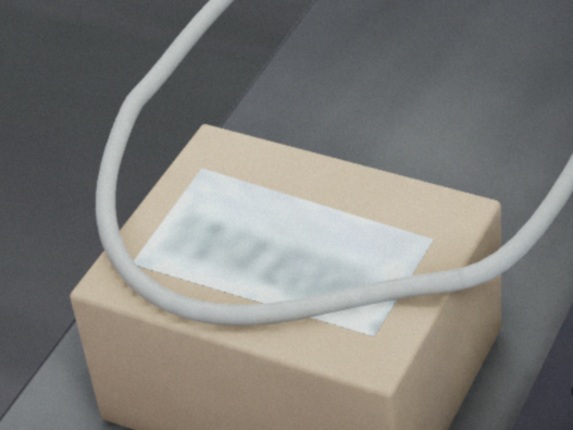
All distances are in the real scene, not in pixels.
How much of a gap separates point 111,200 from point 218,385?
6.1 centimetres

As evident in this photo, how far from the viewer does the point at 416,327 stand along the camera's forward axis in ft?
1.359

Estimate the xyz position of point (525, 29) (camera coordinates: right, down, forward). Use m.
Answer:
(0.083, -0.064, 0.580)

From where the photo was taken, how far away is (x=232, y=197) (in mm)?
454

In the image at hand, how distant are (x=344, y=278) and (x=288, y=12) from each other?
1.377 m

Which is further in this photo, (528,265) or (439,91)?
(439,91)

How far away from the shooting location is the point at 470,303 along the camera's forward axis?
441mm

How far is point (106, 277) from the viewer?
17.20 inches

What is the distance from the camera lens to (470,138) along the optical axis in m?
0.541

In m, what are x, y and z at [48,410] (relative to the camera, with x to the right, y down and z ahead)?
(-0.067, 0.055, 0.473)

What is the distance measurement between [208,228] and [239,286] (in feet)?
0.079

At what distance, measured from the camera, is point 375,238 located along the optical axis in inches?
17.23

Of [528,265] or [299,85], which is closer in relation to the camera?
[528,265]

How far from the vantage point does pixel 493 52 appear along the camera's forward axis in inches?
22.53

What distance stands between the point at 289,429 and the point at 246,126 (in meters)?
0.153

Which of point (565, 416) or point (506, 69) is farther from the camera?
point (506, 69)

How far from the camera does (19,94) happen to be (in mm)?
1728
